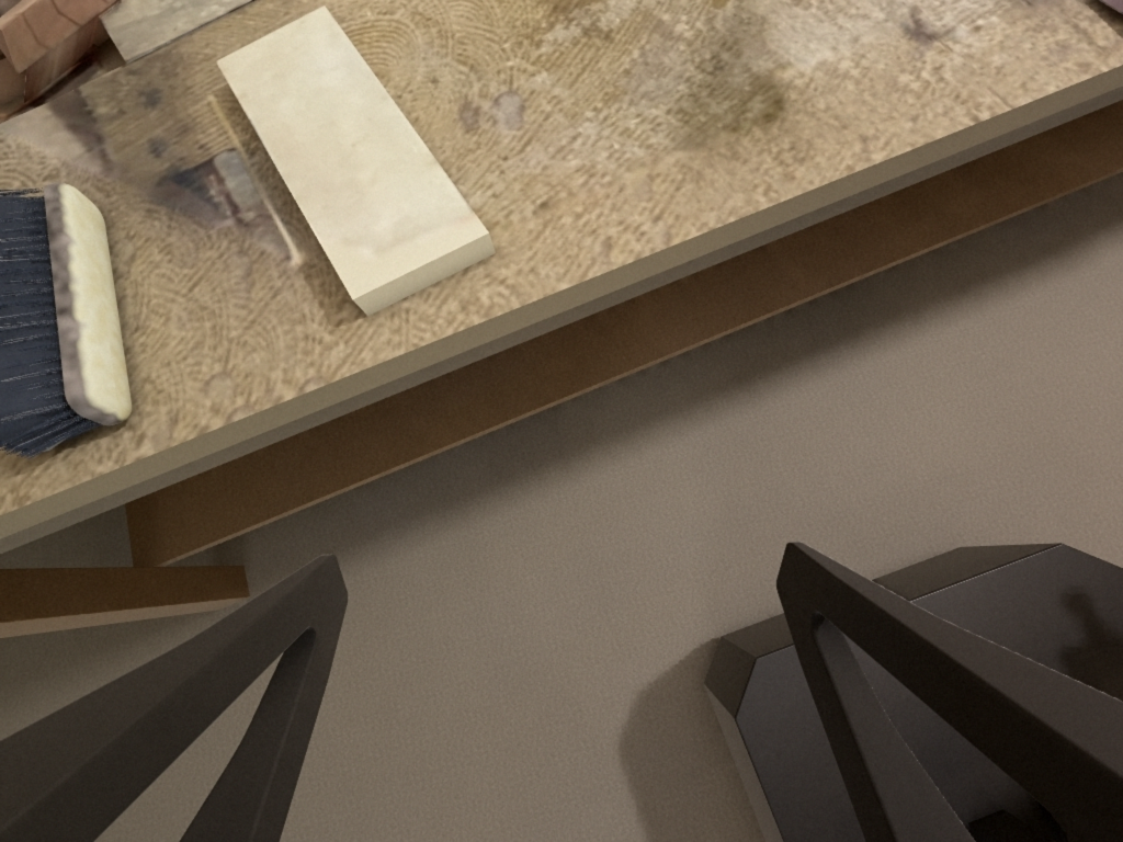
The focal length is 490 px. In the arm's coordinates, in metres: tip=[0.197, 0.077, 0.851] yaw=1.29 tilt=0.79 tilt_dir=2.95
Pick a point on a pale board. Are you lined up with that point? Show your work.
Pale board: pixel (352, 137)
Spot straight below the gripper: (594, 561)
Gap right in the image: about -0.144 m
Gap up in the image: about 0.277 m
Image right, in the arm's axes = (cos(yaw), sin(yaw)) = (cos(1.29), sin(1.29)) = (0.277, 0.961)
Image up, in the arm's axes = (-sin(yaw), cos(yaw)) = (-0.961, 0.277)
Move = gap right * image right + gap up * image up = -0.144 * (0.277, 0.961) + 0.277 * (-0.961, 0.277) = (-0.306, -0.062) m
Goal = tip + move = (0.197, 0.077) + (-0.306, -0.062) = (-0.109, 0.015) m
Length of the move = sqrt((-0.306)^2 + (-0.062)^2) = 0.312 m
Lined up (within 0.02 m)? 0.312 >= 0.02, so no
